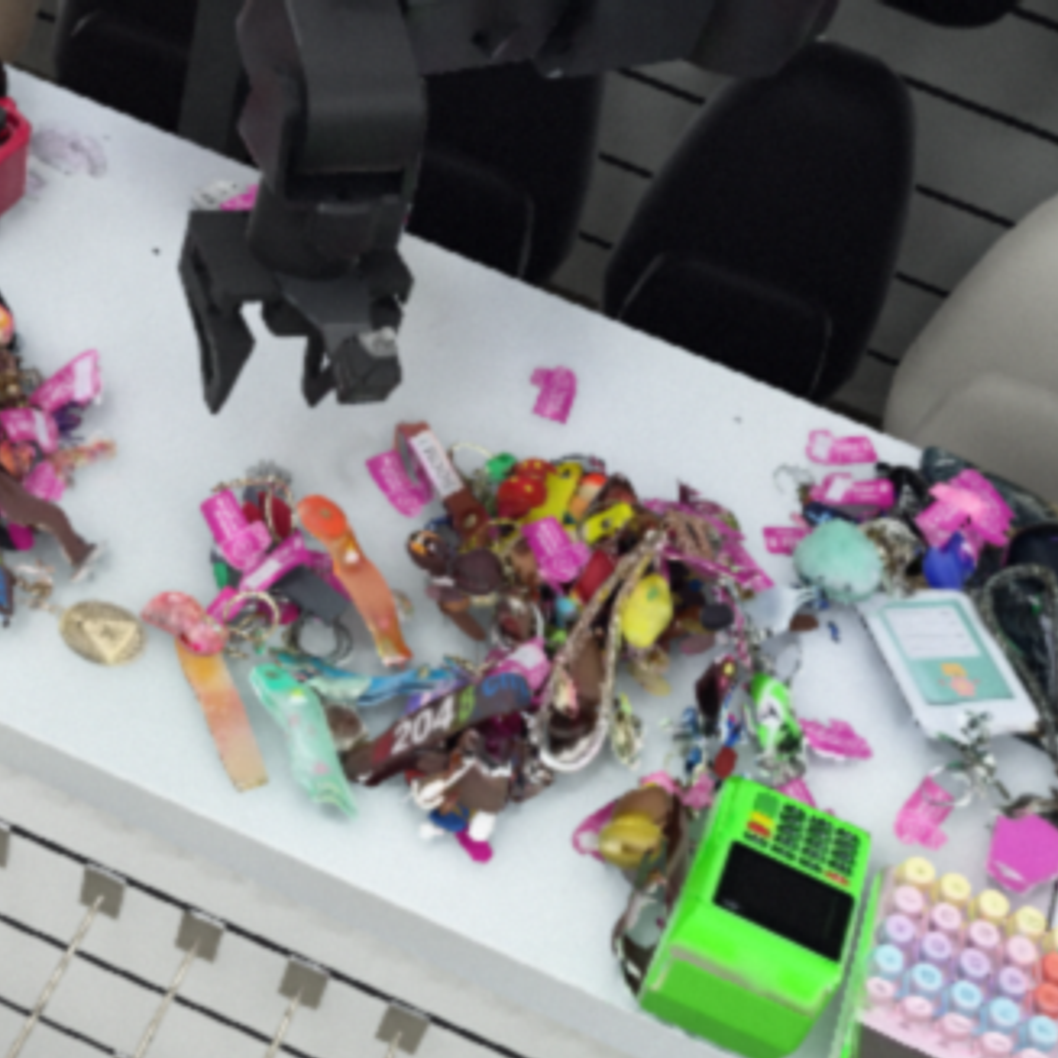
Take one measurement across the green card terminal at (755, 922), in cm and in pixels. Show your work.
Physical span ≈ 8.6 cm
Opposite edges: (679, 893), (847, 958)
Apparent span = √((847 - 679)² + (958 - 893)²) = 180 px
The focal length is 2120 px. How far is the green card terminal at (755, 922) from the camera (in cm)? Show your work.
Depth = focal length · physical span / apparent span = 2120 · 8.6 / 180 = 101.3 cm
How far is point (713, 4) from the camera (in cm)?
106.1
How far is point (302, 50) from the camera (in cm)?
95.7
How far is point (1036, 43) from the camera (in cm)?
225.8
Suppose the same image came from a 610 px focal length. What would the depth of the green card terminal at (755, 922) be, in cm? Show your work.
Depth = focal length · physical span / apparent span = 610 · 8.6 / 180 = 29.1 cm
